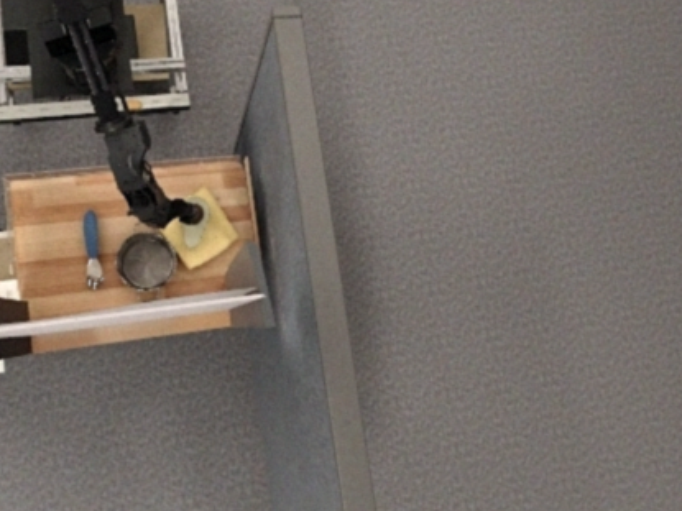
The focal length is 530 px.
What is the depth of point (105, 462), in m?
1.421
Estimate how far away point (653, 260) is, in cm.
173.9
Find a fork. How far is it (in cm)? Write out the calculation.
Location: (89, 234)
Edges: (90, 210), (95, 282)
Span in the image = √((95 - 90)² + (282 - 210)²) = 72 px
True span ≈ 12.1 cm
Distance from the camera = focal length · true span / span in the image = 530 · 12.1 / 72 = 89.1 cm
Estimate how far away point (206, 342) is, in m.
1.498
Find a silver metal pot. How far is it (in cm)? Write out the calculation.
Location: (156, 253)
Edges: (121, 244), (170, 277)
Span in the image = √((170 - 121)² + (277 - 244)²) = 59 px
True span ≈ 9.8 cm
Distance from the camera = focal length · true span / span in the image = 530 · 9.8 / 59 = 88.0 cm
